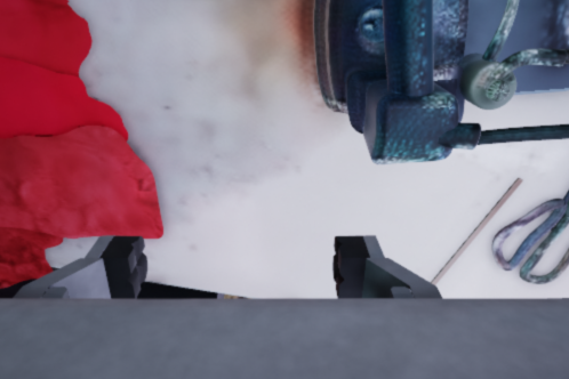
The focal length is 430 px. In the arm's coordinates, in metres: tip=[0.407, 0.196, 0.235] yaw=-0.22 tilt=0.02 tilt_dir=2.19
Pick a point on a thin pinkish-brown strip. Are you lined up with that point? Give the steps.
Thin pinkish-brown strip: pixel (504, 199)
Where the gripper would land: (265, 96)
Error right in the picture ~ 0.244 m
Error up in the picture ~ -0.103 m
Picture right, in the arm's axes = (cos(yaw), sin(yaw)) = (cos(-0.22), sin(-0.22)) = (0.976, -0.218)
Picture up, in the arm's axes = (-sin(yaw), cos(yaw)) = (0.218, 0.976)
Move = error right * picture right + error up * picture up = 0.244 * (0.976, -0.218) + (-0.103) * (0.218, 0.976) = (0.216, -0.154) m
New position = tip + move = (0.407, 0.196) + (0.216, -0.154) = (0.623, 0.042) m
Length of the move = sqrt(0.216**2 + (-0.154)**2) = 0.265 m
Lined up (within 0.02 m)? 0.265 >= 0.02, so no
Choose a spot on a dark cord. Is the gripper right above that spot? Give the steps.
Dark cord: pixel (489, 137)
Where the gripper would land: (265, 96)
Error right in the picture ~ 0.149 m
Error up in the picture ~ 0.004 m
Picture right, in the arm's axes = (cos(yaw), sin(yaw)) = (cos(-0.22), sin(-0.22)) = (0.976, -0.218)
Picture up, in the arm's axes = (-sin(yaw), cos(yaw)) = (0.218, 0.976)
Move = error right * picture right + error up * picture up = 0.149 * (0.976, -0.218) + 0.004 * (0.218, 0.976) = (0.146, -0.029) m
New position = tip + move = (0.407, 0.196) + (0.146, -0.029) = (0.553, 0.167) m
Length of the move = sqrt(0.146**2 + (-0.029)**2) = 0.149 m
Lined up (within 0.02 m)? 0.149 >= 0.02, so no
